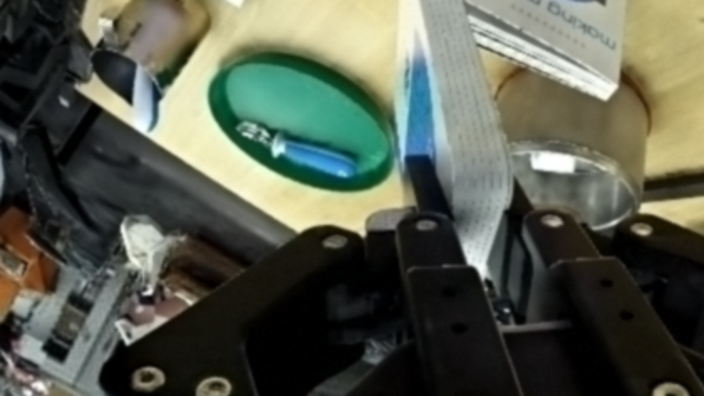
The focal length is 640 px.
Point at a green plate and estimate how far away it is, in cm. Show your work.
Pixel: (299, 93)
Edge pixels: (214, 76), (393, 166)
Apparent size = √((393 - 214)² + (166 - 76)²) = 200 px
True size ≈ 18.3 cm
Depth = focal length × true size / apparent size = 640 × 18.3 / 200 = 58.6 cm
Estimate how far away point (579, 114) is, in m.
0.374
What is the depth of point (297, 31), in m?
0.503
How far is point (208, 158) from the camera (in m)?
0.748
